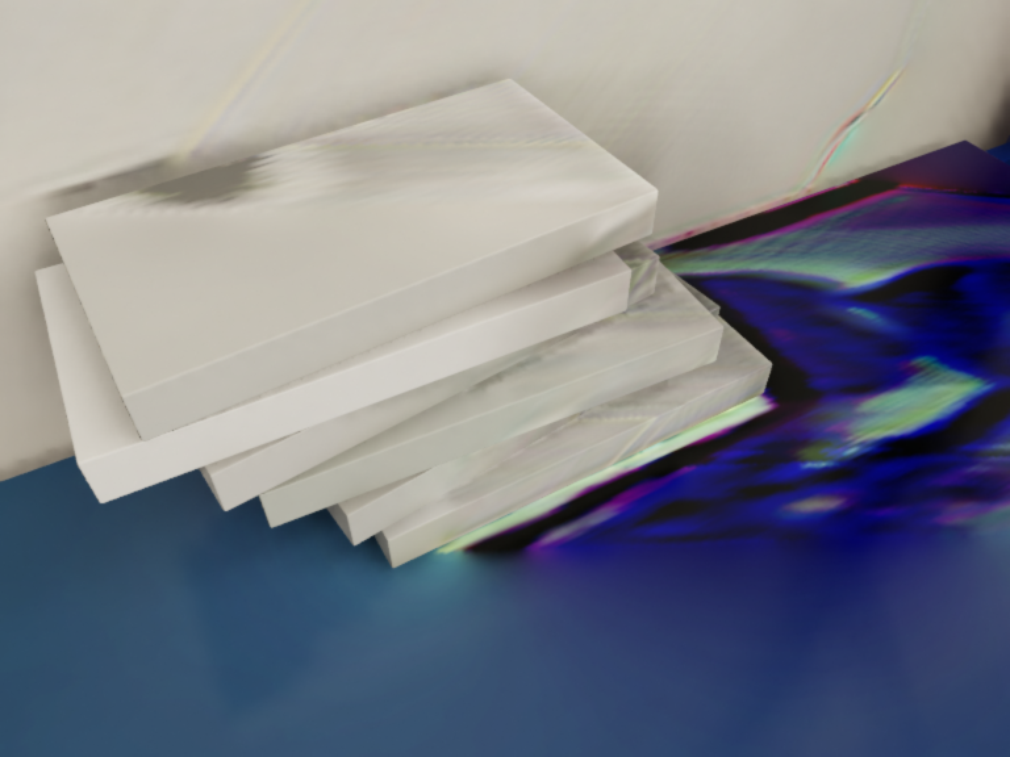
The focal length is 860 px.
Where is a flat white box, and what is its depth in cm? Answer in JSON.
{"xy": [664, 412], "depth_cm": 29.3}
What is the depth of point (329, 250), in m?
0.225
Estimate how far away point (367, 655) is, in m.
0.249
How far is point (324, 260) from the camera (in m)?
0.222
